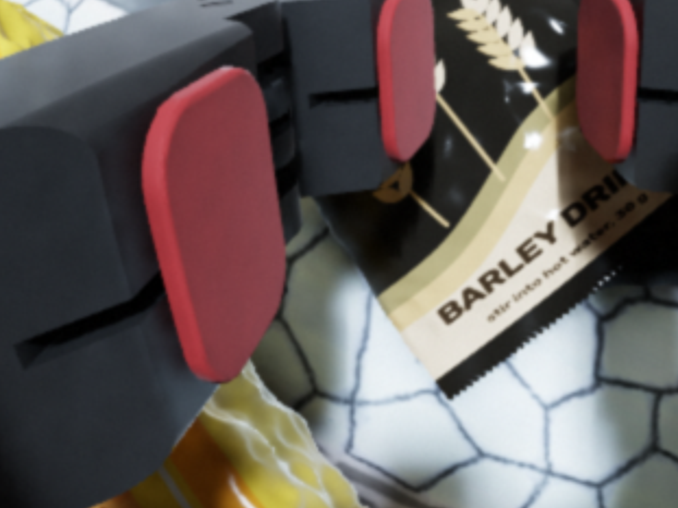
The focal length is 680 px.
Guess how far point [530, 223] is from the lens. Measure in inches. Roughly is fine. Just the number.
7
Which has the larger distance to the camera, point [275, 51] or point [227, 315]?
point [275, 51]
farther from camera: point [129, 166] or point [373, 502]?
point [373, 502]
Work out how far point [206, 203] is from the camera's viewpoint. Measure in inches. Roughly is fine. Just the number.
3
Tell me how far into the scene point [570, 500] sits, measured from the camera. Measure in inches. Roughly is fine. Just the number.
7
